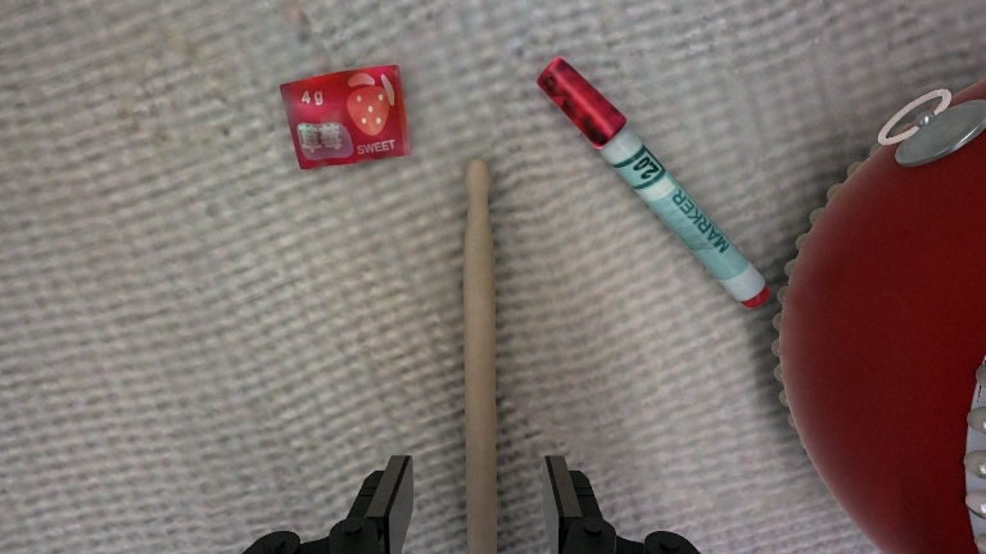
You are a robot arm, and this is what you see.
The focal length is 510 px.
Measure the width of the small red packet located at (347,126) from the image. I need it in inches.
2.2 in.
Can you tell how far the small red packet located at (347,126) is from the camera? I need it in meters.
0.233 m.
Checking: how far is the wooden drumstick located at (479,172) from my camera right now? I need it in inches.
9.2 in.
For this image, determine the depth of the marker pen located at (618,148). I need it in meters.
0.228 m.
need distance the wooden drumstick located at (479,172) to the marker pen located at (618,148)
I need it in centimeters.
6.3 cm.
